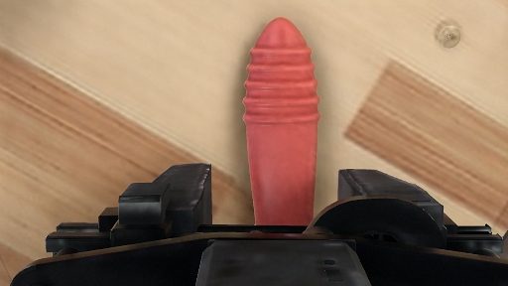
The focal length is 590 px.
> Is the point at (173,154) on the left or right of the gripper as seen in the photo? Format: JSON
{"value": "left"}
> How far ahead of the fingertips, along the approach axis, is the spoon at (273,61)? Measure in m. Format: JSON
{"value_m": 0.012}
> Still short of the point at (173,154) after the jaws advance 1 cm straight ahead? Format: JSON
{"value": true}
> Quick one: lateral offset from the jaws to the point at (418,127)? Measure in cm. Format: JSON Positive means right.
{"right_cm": 4.9}
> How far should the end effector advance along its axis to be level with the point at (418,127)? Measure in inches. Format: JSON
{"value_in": 0.9}
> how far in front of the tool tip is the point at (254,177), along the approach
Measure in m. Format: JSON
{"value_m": 0.010}
